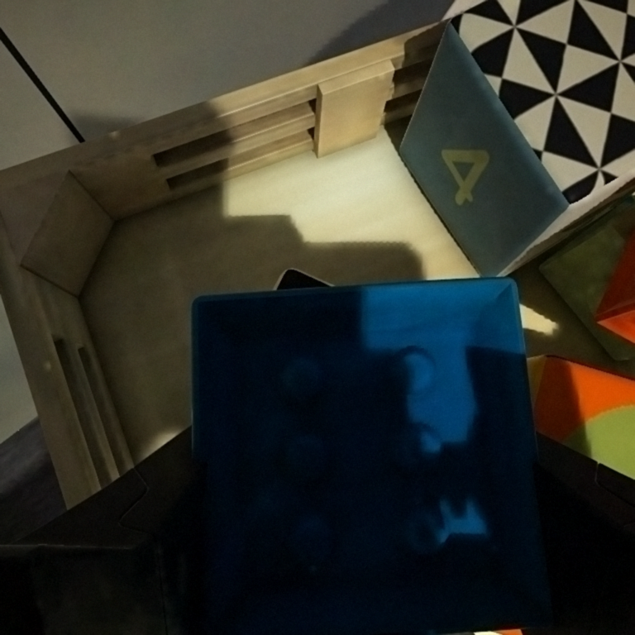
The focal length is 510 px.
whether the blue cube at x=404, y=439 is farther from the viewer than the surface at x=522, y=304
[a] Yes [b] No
[b]
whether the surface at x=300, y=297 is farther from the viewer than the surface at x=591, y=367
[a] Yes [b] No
[b]
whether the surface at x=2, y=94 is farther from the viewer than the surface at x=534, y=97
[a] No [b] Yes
[b]
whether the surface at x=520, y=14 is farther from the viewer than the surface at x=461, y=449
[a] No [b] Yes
[b]
